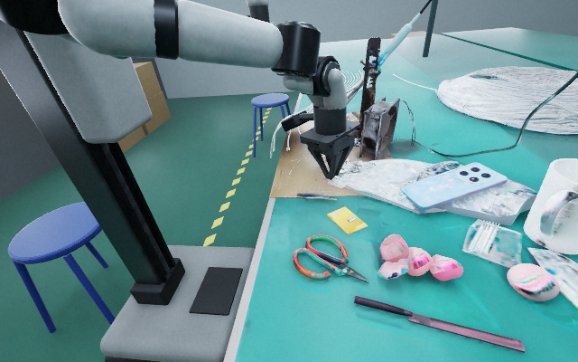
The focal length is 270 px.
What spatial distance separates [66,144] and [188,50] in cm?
57.9

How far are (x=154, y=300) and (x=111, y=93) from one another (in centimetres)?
74.8

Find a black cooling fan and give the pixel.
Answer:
(382, 136)

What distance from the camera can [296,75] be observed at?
0.353 meters

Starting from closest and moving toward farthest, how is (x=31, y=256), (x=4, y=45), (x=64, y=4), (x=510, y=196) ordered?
(x=64, y=4), (x=510, y=196), (x=4, y=45), (x=31, y=256)

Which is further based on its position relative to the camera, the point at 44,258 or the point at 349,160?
the point at 44,258

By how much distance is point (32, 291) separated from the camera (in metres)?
1.040

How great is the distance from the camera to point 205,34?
291 millimetres

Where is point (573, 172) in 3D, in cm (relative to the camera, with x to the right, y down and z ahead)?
(40.2, -1.2, 37.6)

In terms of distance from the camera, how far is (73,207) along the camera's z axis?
1120mm

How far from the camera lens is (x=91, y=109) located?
0.562m

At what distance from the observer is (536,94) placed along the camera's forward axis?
2.340 ft

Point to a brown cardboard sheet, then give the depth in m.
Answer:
(304, 170), 0.619 m

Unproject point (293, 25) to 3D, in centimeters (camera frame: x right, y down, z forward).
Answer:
(0.6, -19.0, 32.6)

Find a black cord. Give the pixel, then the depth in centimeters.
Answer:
[537,108], 42.9 centimeters

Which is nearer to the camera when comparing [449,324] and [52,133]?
[449,324]

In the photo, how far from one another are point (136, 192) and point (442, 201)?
82.8 centimetres

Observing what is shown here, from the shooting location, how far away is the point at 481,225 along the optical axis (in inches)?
16.89

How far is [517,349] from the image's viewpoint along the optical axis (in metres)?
0.280

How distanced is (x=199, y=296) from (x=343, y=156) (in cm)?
82.4

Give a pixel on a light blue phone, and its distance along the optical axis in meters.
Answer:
[437,184], 0.490 meters
